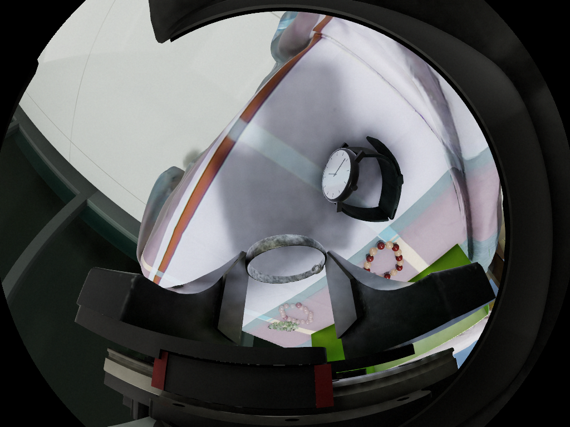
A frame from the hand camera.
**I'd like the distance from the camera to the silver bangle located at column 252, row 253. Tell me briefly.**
Close to 0.124 metres.

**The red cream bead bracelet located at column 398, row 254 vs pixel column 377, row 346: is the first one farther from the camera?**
yes

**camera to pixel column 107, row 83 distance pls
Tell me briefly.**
Maybe 0.389 metres.

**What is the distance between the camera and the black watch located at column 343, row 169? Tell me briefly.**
Looks like 0.115 metres.

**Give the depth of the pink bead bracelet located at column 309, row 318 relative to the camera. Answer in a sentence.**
It's 0.259 metres away.

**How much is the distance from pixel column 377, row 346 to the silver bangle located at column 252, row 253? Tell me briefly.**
Roughly 0.088 metres in a straight line.

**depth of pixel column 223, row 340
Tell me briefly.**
Roughly 0.086 metres from the viewpoint.

